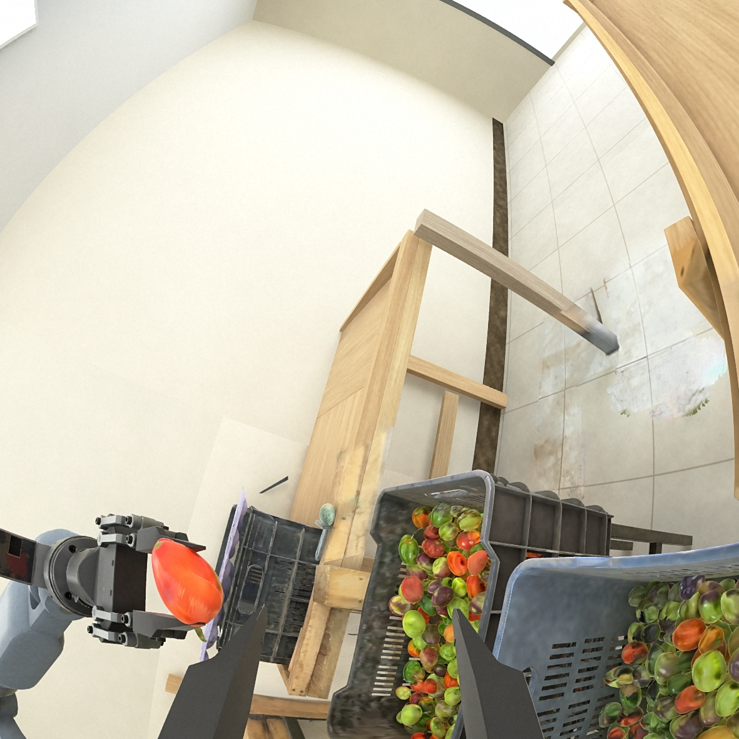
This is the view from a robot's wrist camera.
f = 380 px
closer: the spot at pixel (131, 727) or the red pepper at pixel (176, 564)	red pepper at pixel (176, 564)
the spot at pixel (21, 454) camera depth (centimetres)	104.3
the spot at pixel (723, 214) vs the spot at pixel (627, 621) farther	spot at pixel (627, 621)
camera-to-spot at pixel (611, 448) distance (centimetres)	116.3
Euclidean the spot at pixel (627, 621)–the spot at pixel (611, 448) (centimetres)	93.2
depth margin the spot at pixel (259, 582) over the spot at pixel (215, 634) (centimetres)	56.5
